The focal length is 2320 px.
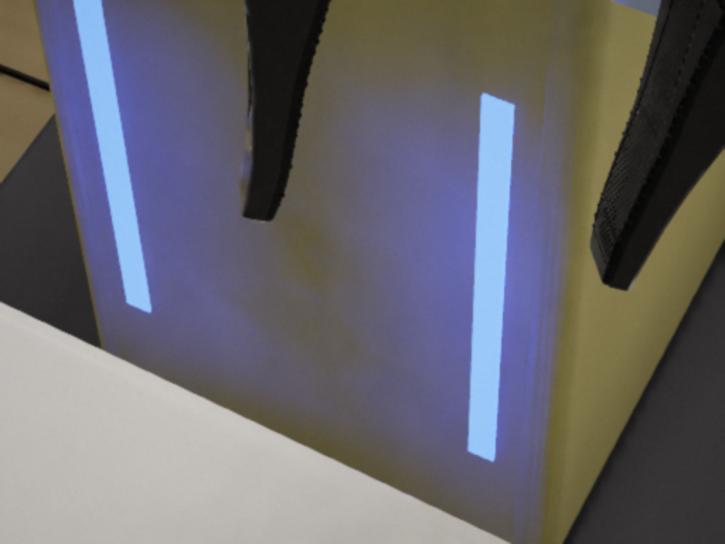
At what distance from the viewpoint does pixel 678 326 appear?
1.47 metres

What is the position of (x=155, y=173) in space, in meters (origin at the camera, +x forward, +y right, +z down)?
(1.195, -0.107, -0.051)

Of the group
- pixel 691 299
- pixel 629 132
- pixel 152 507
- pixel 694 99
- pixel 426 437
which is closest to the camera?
pixel 694 99

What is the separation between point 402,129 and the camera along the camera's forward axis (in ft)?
3.48

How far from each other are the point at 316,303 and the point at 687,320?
34.2 centimetres

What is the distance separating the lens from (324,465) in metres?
0.67

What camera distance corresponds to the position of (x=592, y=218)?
107.1cm

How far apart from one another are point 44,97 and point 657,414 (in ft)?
1.80

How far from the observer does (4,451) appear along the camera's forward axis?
0.68 metres

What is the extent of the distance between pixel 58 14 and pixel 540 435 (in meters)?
0.33

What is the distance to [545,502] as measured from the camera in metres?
1.27

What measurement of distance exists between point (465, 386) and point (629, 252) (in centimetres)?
74.4

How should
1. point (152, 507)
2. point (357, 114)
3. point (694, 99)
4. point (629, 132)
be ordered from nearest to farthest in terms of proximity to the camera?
point (694, 99)
point (629, 132)
point (152, 507)
point (357, 114)

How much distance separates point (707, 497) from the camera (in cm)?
139.4

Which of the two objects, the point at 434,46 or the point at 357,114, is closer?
the point at 434,46

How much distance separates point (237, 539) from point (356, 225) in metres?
0.49

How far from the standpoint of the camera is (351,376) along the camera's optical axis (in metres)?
1.26

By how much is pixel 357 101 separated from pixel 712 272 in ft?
1.62

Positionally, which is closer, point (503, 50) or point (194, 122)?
point (503, 50)

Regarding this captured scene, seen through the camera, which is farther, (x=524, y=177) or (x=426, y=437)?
(x=426, y=437)

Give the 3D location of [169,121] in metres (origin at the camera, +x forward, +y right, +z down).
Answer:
(1.150, -0.096, -0.075)

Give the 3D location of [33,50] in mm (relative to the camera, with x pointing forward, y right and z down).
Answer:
(1740, -247, -167)

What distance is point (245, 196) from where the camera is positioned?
1.488ft
